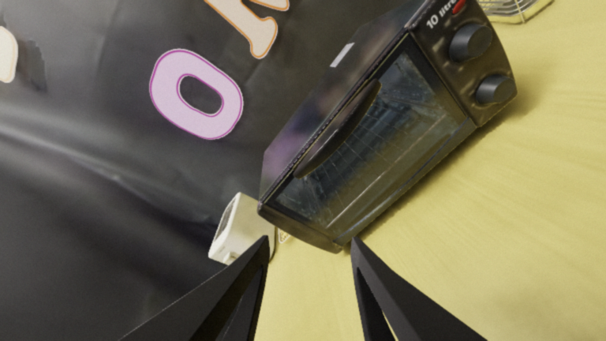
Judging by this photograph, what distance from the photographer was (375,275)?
0.067 m

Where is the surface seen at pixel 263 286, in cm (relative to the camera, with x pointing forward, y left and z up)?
(9.5, 2.0, -5.9)

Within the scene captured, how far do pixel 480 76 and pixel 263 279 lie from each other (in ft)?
1.068

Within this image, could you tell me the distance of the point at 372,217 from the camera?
1.058 feet

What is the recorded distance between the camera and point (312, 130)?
0.267 meters

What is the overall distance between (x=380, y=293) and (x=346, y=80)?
0.266 m

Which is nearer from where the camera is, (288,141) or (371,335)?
(371,335)

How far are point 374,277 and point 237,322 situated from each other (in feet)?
0.199

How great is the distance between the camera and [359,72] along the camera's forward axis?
244mm

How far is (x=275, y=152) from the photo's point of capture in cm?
37.4

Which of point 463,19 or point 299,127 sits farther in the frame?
point 299,127

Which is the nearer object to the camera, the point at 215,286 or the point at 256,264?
the point at 215,286

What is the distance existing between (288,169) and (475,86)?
10.36 inches

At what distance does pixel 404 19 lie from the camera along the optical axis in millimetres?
219

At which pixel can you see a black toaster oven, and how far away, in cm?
(378, 153), 26.8 cm

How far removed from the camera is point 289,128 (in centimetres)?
39.5

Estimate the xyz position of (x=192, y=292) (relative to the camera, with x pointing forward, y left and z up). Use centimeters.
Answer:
(5.7, 3.4, -3.7)

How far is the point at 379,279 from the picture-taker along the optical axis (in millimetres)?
64
